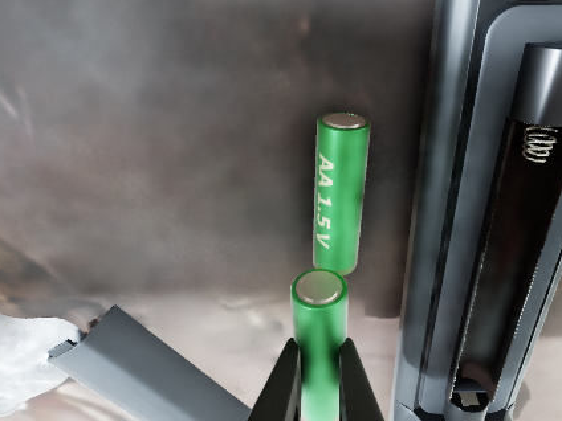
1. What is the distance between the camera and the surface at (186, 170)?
123 millimetres
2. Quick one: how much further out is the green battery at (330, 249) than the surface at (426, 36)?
23 millimetres
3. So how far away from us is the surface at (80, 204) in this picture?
134 millimetres
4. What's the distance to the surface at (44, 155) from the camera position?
125 millimetres
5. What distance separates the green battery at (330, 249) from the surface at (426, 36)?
64 millimetres
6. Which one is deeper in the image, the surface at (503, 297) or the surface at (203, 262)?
The surface at (203, 262)
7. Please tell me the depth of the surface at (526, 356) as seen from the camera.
135 millimetres
